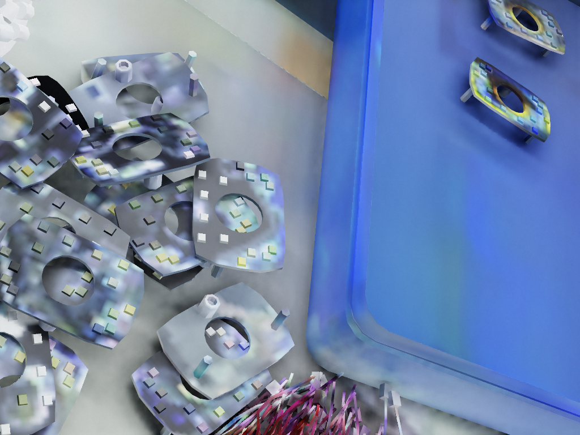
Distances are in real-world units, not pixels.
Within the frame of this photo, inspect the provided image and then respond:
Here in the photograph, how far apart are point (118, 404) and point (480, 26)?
0.37 metres

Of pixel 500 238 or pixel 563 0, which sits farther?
pixel 563 0

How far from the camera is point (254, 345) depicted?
535 mm

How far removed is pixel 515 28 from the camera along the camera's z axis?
2.426 ft

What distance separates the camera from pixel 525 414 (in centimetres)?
58.3

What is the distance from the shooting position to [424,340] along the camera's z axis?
0.61m

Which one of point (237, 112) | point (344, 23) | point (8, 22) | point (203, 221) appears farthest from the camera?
point (344, 23)

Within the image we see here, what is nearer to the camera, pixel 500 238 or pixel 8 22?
pixel 8 22

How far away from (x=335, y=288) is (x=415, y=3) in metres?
0.24

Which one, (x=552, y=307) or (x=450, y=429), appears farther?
(x=552, y=307)

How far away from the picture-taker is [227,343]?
532 millimetres

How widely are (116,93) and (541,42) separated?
309 millimetres

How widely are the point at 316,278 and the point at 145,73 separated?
129mm

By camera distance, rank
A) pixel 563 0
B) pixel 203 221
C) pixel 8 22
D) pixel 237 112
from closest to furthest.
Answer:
pixel 203 221 → pixel 8 22 → pixel 237 112 → pixel 563 0

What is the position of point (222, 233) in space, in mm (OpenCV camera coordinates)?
(-29, 7, 516)

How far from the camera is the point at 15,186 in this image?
49.9cm

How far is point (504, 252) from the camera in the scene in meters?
0.67

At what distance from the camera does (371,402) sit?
577 mm

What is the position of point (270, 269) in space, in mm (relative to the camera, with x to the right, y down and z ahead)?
(-8, 22, 512)

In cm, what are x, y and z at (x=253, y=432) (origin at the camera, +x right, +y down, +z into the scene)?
(-1.6, 9.4, 52.1)

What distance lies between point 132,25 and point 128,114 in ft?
0.21

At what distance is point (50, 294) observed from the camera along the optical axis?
19.00 inches

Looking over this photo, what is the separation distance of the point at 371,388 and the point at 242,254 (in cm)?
11.3
